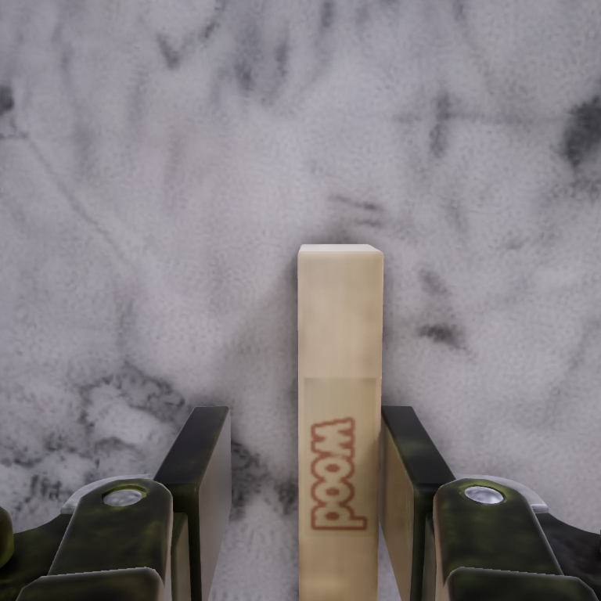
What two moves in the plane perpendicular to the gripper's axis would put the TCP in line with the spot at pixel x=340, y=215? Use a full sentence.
The sideways and vertical offset from the gripper's axis to the spot at pixel x=340, y=215 is 0.8 cm right and 4.7 cm up.
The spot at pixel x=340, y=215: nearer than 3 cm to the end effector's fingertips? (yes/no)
no
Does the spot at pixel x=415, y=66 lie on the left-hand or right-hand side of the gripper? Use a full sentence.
Aligning the TCP with the spot at pixel x=415, y=66 requires a shift to the right.
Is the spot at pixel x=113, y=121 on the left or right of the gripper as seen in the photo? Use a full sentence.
To line up with the spot at pixel x=113, y=121, the gripper must shift left.
